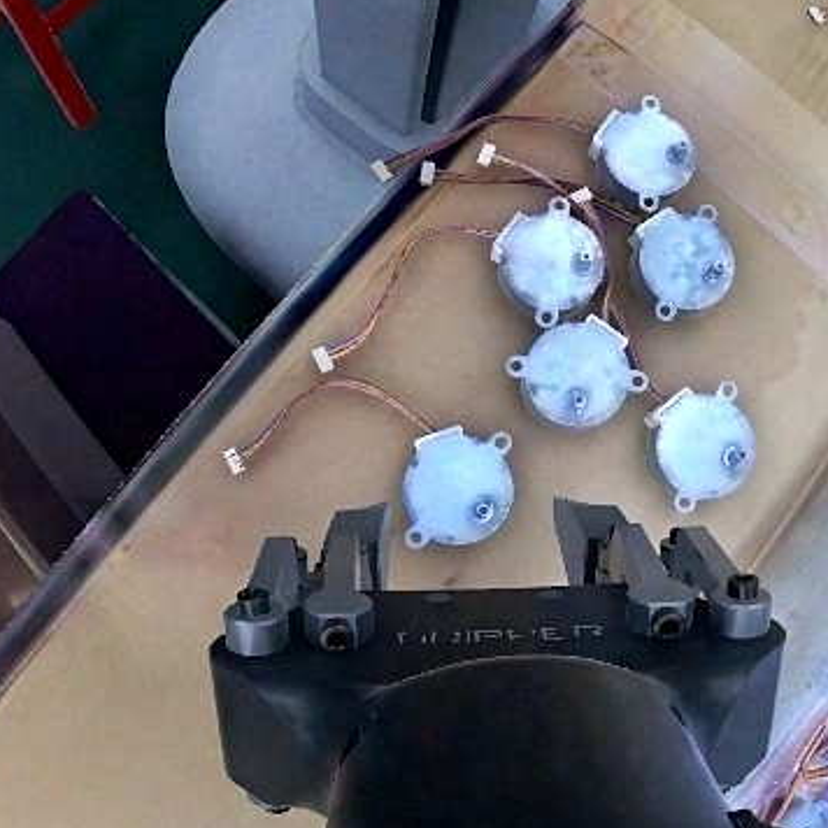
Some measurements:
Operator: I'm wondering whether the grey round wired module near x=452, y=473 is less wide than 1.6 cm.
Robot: no
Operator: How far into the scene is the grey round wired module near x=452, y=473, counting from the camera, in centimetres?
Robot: about 26.3 cm
